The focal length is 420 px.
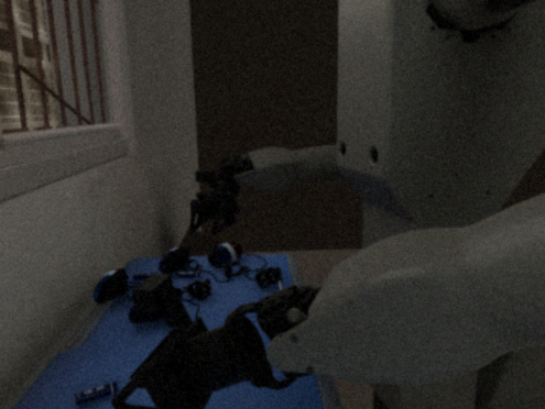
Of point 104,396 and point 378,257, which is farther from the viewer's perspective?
point 104,396

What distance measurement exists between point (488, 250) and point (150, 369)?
0.310 meters

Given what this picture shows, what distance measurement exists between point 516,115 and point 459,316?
1.745 ft

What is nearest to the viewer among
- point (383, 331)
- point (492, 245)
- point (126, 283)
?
point (492, 245)

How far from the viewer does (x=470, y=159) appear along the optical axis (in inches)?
27.14

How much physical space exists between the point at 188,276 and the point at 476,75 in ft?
2.124

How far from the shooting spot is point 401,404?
30.63 inches

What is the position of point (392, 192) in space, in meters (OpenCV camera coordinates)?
(0.187, -0.019, 0.671)

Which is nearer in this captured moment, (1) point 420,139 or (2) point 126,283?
(1) point 420,139

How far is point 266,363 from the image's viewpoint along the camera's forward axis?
1.405 feet

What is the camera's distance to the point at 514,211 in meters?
0.294

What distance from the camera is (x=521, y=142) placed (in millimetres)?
707

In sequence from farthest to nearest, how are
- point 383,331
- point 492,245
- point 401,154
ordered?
1. point 401,154
2. point 383,331
3. point 492,245

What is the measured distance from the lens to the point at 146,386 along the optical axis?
0.399 metres

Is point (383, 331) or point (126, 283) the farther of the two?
point (126, 283)

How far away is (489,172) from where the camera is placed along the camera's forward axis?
0.703m

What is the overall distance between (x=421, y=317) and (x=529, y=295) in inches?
2.64

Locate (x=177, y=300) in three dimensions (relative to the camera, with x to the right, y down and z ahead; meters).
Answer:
(-0.099, 0.099, 0.426)

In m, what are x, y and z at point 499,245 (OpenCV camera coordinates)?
(0.147, 0.027, 0.282)

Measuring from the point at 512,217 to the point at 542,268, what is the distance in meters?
0.042

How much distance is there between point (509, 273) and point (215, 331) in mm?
264

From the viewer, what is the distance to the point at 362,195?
825 mm

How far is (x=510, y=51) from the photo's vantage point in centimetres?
66.6
